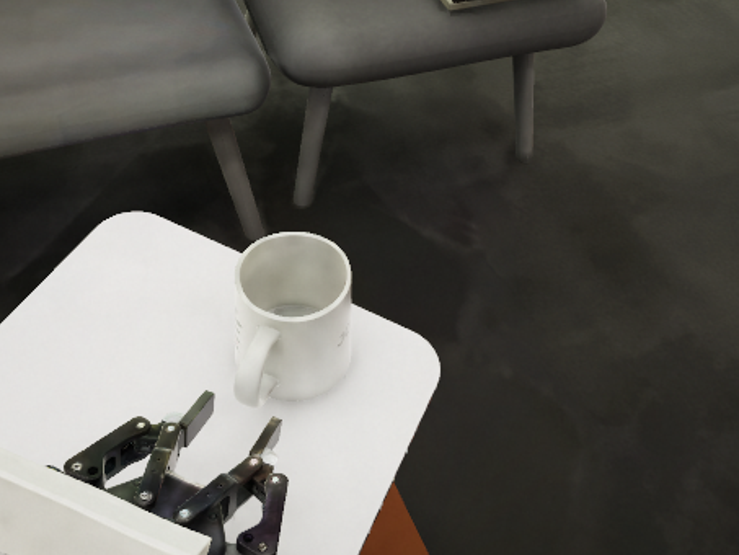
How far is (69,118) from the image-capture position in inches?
43.24

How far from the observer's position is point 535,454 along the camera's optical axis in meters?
1.280

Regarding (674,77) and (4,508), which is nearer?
(4,508)

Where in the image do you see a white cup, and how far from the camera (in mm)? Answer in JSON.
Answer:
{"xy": [276, 330], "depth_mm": 530}

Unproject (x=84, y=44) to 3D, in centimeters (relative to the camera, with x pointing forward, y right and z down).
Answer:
(115.6, -45.1, -36.7)

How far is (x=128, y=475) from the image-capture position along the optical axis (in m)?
0.546

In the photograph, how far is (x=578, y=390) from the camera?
1.371 m

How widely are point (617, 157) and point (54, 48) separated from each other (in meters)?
1.290

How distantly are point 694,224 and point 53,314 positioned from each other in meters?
1.469

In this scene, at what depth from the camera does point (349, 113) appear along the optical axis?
1.836 m

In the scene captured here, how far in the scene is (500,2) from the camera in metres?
1.354

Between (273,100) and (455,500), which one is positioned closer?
(455,500)

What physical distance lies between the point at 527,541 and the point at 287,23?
969 millimetres

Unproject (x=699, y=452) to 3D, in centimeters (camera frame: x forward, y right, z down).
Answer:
(130.9, 58.8, 31.3)

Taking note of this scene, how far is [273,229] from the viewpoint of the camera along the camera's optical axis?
61.70 inches

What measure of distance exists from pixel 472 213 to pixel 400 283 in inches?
10.69

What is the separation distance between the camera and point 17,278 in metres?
1.431

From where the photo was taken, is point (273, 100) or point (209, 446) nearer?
point (209, 446)
